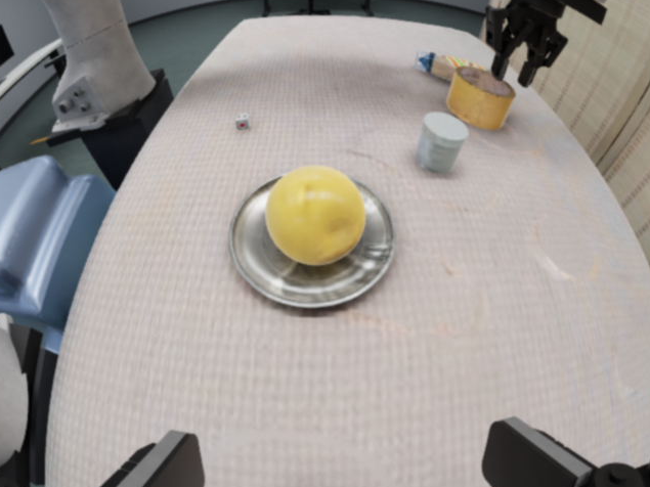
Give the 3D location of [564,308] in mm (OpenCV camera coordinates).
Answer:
(230, 60, 216)

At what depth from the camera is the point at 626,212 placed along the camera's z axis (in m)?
0.36

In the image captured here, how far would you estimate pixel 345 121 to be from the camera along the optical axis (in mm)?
349

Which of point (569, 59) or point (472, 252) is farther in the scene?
point (569, 59)

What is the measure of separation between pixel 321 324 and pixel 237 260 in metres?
0.08

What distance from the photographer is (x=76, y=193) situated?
35.1cm

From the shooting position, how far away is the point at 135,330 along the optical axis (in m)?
0.20

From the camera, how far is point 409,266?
0.786 feet

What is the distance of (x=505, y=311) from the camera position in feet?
0.71

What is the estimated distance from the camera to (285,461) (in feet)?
0.52

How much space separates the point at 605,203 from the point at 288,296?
0.46 m

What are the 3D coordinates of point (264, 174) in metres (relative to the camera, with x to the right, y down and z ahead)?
(-0.061, -0.071, 0.295)

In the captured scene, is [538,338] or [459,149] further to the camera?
[459,149]

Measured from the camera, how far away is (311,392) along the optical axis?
185 mm

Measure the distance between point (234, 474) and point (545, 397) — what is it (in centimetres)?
24.3

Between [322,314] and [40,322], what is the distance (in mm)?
399

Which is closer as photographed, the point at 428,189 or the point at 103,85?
the point at 428,189
